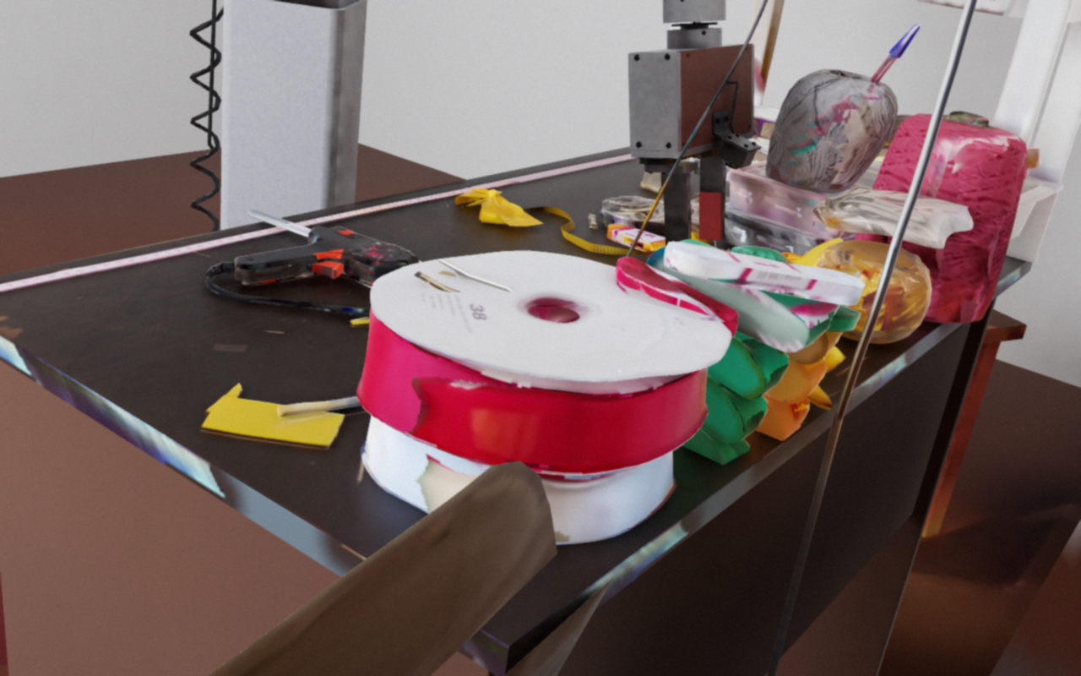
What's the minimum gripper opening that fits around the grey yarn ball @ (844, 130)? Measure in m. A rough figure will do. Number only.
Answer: 0.09
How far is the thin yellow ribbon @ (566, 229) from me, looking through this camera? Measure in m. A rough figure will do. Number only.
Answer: 1.01
